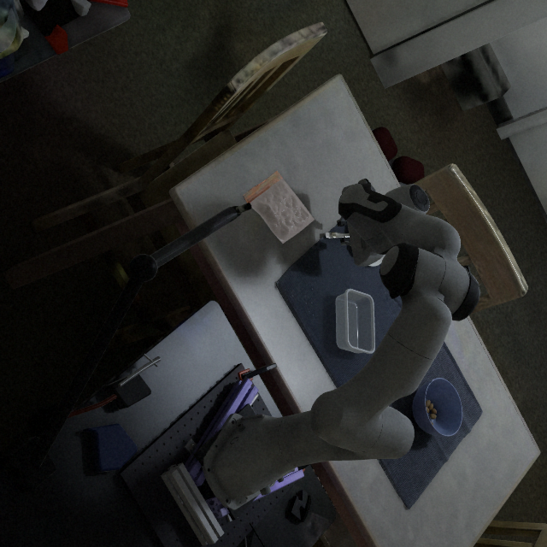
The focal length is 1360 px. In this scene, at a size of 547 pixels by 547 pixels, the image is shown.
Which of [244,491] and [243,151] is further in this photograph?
[243,151]

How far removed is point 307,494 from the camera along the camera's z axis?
314.9cm

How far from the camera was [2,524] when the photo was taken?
8.459ft

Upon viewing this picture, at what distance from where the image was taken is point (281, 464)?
288.8cm

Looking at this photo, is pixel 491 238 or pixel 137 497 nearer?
pixel 137 497

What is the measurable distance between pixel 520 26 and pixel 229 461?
7.543 feet

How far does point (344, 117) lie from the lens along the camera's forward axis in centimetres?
357.6

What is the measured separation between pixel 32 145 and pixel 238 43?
993 millimetres

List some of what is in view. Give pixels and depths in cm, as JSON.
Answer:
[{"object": "blue bowl", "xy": [447, 398], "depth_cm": 352.0}, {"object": "clear plastic container", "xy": [348, 312], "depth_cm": 339.0}, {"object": "chair", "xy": [240, 93], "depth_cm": 343.4}, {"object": "blue case", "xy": [120, 449], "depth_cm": 278.9}]

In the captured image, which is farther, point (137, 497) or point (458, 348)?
point (458, 348)

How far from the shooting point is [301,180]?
339.2 centimetres

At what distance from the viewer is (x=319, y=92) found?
138.81 inches

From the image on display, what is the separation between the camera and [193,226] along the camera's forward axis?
3.10 metres

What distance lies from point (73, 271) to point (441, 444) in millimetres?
1118

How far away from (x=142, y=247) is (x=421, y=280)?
1.42 metres

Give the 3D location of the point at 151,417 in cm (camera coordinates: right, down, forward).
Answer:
(-25.9, 30.7, 289.7)

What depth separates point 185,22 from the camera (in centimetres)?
434.3

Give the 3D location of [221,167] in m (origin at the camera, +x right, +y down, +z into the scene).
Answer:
(-0.122, -0.249, 3.202)
